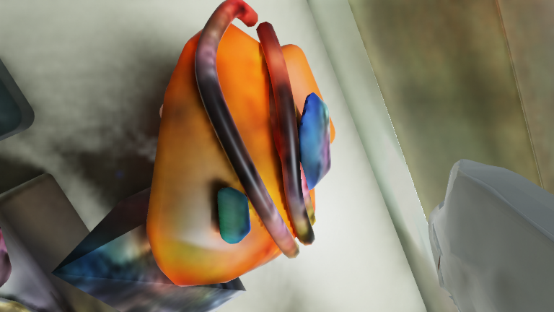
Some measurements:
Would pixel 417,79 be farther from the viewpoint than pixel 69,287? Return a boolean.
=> True
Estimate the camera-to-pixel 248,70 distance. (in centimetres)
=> 12.2
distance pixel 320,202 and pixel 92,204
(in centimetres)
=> 17.0
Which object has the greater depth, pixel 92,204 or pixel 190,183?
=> pixel 92,204
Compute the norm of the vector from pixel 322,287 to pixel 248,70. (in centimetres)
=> 23.2
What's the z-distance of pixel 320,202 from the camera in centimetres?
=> 28.8
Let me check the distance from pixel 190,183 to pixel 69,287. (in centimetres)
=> 9.9
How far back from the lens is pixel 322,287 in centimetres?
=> 29.7
